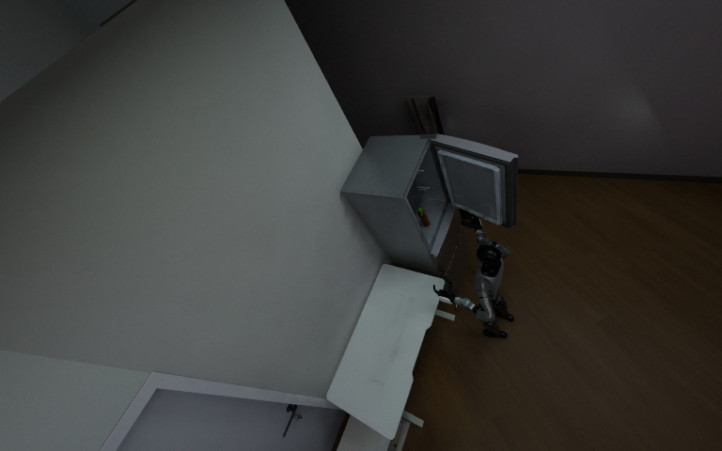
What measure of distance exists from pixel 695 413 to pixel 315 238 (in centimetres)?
282.9

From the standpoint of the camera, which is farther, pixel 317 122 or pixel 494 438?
pixel 494 438

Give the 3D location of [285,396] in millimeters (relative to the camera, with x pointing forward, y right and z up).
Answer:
(1839, -491, -1106)

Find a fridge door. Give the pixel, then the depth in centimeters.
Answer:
[486, 167], 165.5 centimeters

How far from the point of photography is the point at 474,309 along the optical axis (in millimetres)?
1879

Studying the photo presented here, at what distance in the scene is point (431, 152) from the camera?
196.0 centimetres

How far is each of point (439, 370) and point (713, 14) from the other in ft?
10.40

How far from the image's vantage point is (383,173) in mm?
1878

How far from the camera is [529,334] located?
2.54 m

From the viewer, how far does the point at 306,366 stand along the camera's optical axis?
1.99 m

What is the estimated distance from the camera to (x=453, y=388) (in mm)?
2543

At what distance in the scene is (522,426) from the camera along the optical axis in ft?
7.32

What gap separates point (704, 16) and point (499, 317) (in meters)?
2.51

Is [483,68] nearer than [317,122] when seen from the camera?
No

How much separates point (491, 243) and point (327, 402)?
1788mm

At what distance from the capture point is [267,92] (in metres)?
1.40

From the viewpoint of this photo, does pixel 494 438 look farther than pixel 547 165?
No

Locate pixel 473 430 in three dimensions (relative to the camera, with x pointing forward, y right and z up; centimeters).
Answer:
(233.1, 92.3, -168.8)
